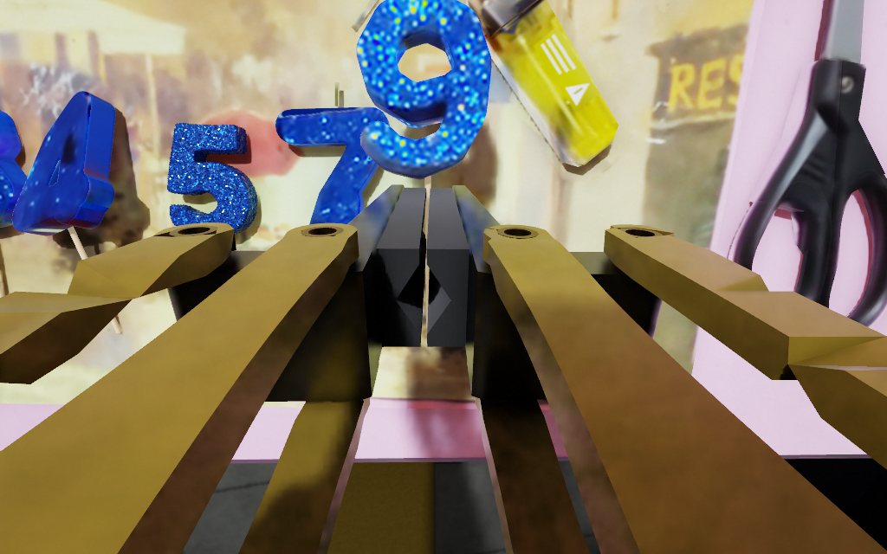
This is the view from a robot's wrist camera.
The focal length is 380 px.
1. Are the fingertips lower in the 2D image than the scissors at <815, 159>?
Yes.
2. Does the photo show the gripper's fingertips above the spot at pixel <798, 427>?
Yes.
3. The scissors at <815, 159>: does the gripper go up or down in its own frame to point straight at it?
It's up in the gripper's frame.
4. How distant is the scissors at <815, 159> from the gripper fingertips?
My estimate: 0.173 metres.
